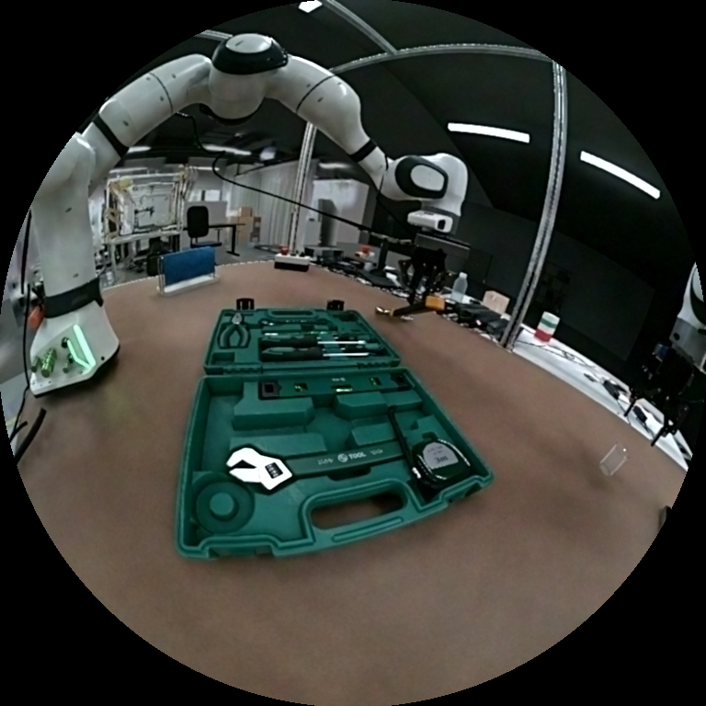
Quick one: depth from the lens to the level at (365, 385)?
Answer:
0.363m
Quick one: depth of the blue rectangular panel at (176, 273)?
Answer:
0.624m
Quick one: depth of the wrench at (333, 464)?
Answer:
0.233m
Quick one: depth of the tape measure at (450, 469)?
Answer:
0.241m
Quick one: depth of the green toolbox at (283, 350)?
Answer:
0.377m
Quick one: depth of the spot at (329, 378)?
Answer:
0.363m
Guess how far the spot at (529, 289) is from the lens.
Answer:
0.594m
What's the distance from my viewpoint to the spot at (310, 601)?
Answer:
0.132m
